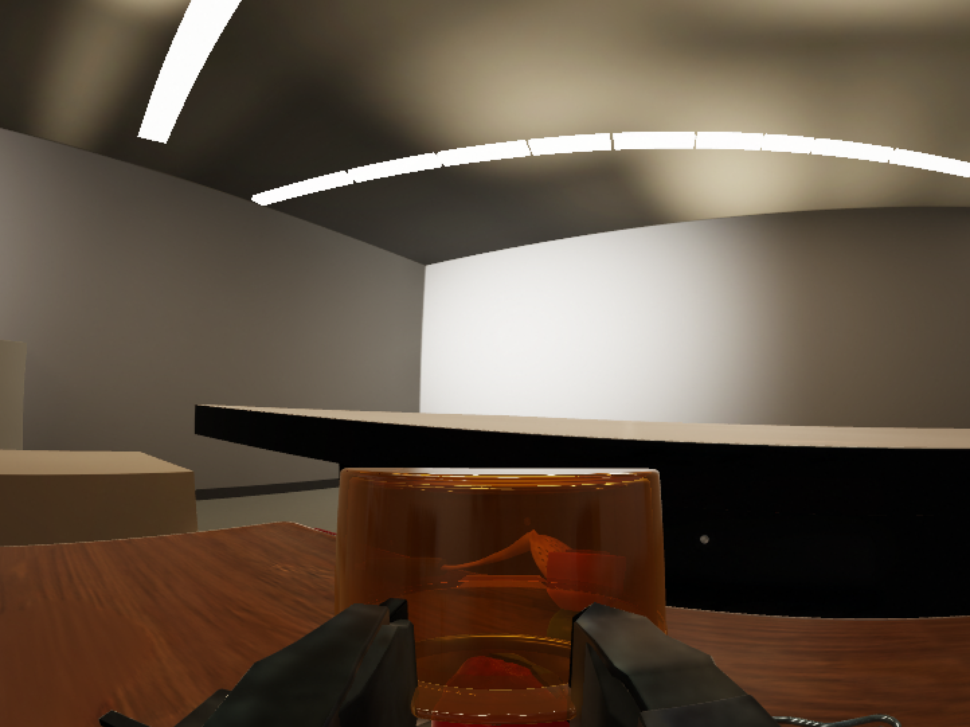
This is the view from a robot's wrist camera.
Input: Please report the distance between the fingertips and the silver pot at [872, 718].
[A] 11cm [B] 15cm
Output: A
